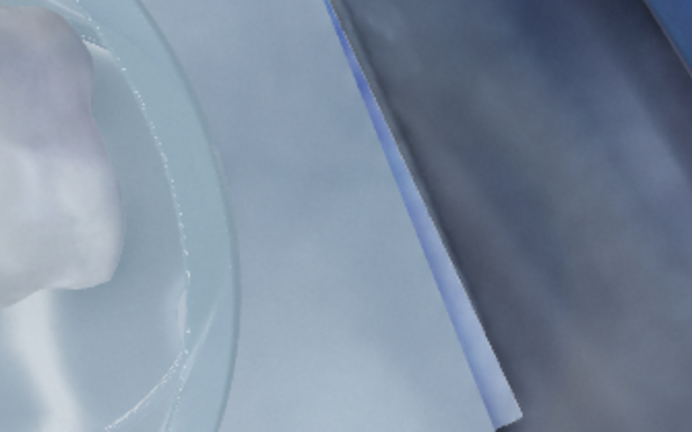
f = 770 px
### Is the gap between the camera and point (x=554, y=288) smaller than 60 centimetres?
yes

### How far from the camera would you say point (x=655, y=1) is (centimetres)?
24.4 centimetres

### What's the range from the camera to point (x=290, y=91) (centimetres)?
26.1 centimetres

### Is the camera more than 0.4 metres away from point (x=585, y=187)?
no

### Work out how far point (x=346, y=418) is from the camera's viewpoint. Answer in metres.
0.264 metres

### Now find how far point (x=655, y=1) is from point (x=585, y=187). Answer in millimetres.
64 millimetres

